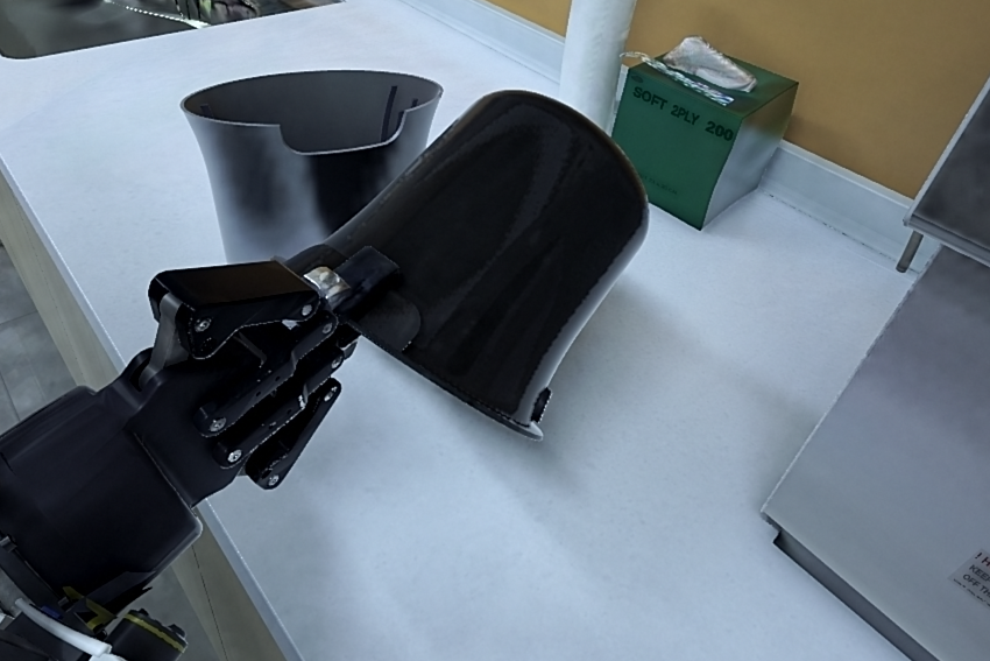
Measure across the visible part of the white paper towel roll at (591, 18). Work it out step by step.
Actual size ≈ 6.1 cm
Opposite edges: (569, 13), (629, 27)
Size in pixels = √((629 − 569)² + (27 − 13)²) = 62 px
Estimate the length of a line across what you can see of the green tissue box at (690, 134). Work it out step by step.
Actual size ≈ 15.9 cm
Opposite edges: (618, 107), (767, 163)
Size in pixels = √((767 − 618)² + (163 − 107)²) = 159 px
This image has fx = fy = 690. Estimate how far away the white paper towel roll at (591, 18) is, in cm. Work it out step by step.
Distance from the camera = focal length × actual size / size in pixels = 690 × 6.1 / 62 = 67.9 cm
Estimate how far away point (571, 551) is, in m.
0.387
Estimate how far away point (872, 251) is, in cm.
63.5
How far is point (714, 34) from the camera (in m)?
0.712
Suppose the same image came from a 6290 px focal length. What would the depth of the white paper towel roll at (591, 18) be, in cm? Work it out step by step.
Distance from the camera = focal length × actual size / size in pixels = 6290 × 6.1 / 62 = 618.9 cm
